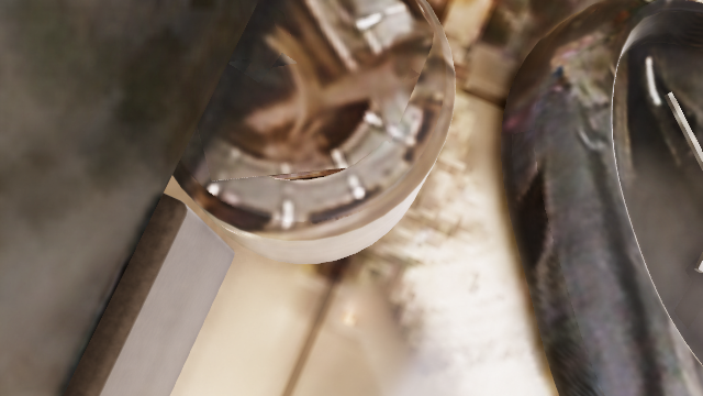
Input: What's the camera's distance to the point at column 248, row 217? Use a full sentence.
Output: Seen from the camera, the point at column 248, row 217 lies at a depth of 12.0 inches.
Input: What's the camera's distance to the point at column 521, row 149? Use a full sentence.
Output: Seen from the camera, the point at column 521, row 149 lies at a depth of 15.1 inches.
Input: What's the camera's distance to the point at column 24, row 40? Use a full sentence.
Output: Seen from the camera, the point at column 24, row 40 lies at a depth of 7.0 inches.
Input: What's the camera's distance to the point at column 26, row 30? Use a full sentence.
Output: Seen from the camera, the point at column 26, row 30 lies at a depth of 7.0 inches.
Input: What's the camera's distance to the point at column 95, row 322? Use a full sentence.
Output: Seen from the camera, the point at column 95, row 322 lies at a depth of 10.4 inches.
